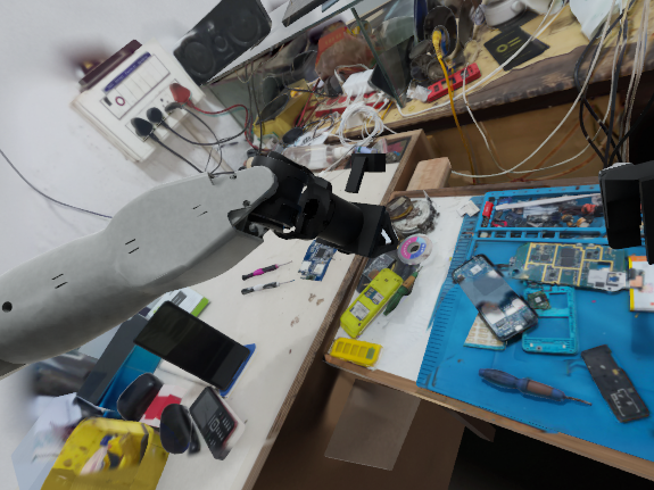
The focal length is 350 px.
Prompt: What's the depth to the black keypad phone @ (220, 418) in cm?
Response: ~56.2cm

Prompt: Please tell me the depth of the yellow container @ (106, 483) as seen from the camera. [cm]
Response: ~64.3cm

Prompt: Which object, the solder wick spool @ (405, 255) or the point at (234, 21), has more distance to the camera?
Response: The point at (234, 21)

